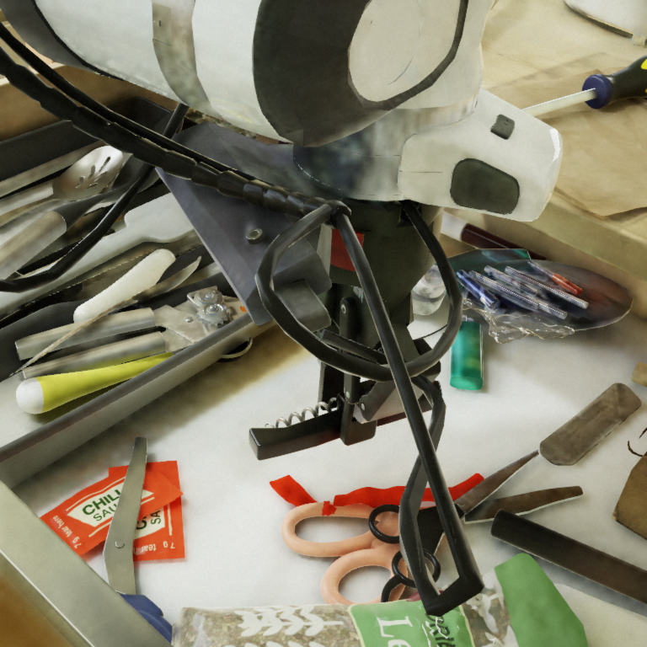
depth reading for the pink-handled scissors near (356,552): 52.9 cm.
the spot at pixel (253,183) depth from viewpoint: 38.8 cm.
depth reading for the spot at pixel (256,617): 44.8 cm.
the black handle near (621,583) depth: 51.8 cm.
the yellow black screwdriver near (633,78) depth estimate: 60.0 cm.
